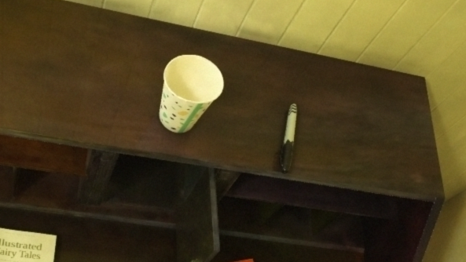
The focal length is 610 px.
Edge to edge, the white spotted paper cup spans 3.3 inches.
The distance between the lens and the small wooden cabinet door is 41.7 inches.
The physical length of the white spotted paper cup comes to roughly 4.8 inches.
